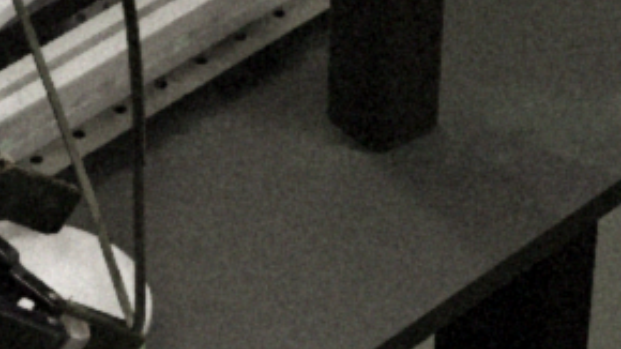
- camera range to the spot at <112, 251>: 1.52 m
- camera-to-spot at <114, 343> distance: 1.50 m
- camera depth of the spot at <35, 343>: 1.45 m
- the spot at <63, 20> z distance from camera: 1.75 m
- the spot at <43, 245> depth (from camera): 1.57 m
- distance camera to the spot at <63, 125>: 1.57 m
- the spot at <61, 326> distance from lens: 1.46 m
